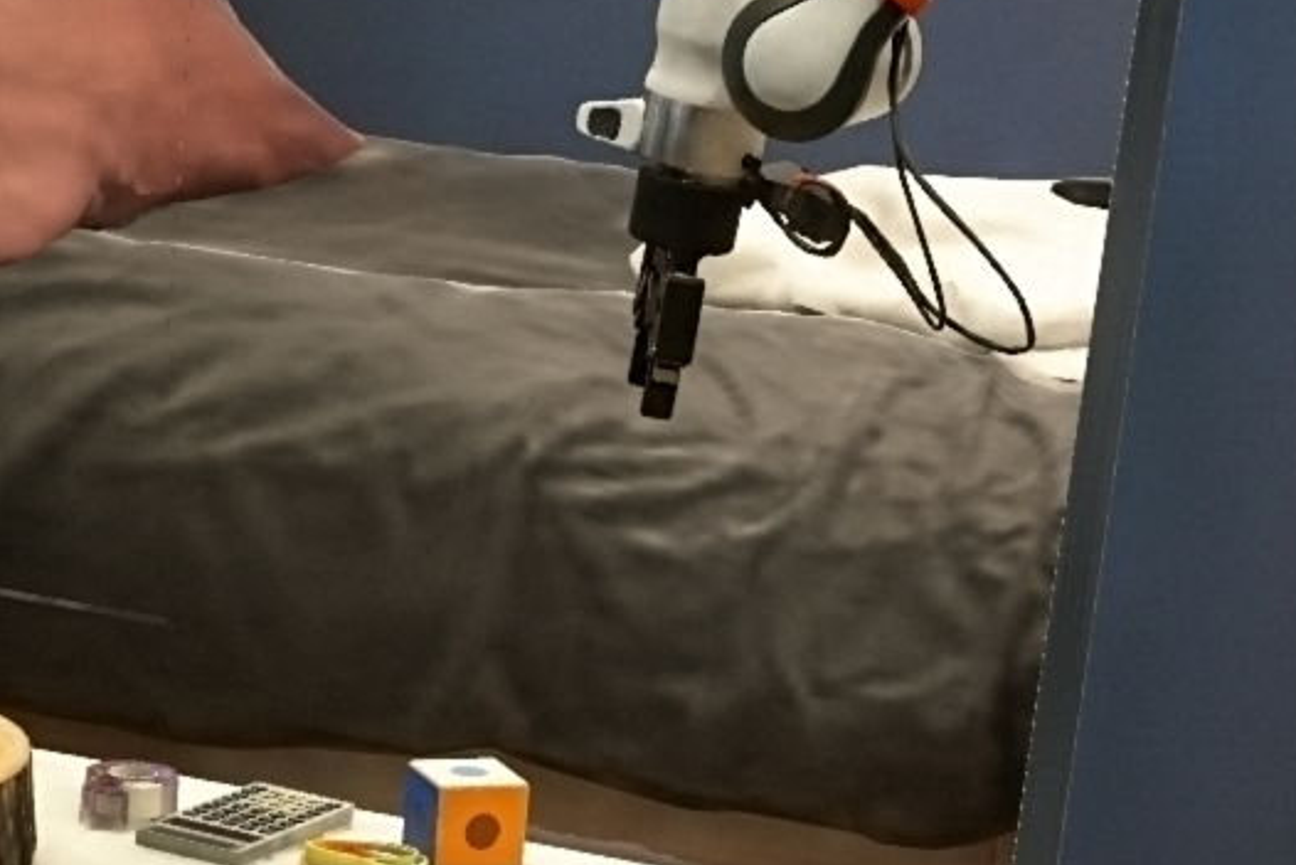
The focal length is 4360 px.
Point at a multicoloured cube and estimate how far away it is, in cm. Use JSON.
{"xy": [474, 824], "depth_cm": 252.1}
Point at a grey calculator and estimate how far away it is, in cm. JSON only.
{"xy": [222, 826], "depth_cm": 254.8}
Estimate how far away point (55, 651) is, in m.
3.974
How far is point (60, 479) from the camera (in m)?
3.992
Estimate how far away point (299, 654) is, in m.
3.890
